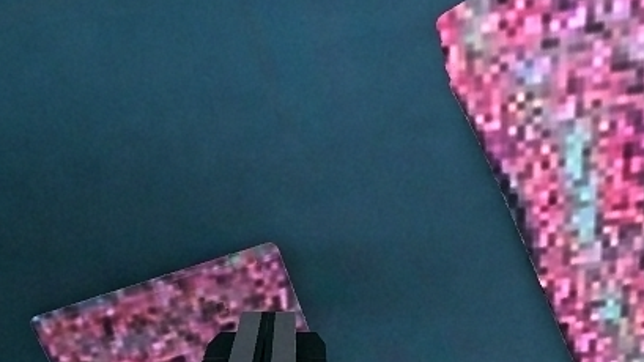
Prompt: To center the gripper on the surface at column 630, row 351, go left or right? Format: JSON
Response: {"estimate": "right"}

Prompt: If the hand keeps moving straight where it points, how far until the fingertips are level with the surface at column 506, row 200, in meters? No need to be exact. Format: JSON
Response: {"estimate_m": 0.04}

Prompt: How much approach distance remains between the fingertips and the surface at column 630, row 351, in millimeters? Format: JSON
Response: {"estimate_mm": 38}

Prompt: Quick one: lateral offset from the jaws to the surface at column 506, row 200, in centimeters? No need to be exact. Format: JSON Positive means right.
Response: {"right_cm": 7}

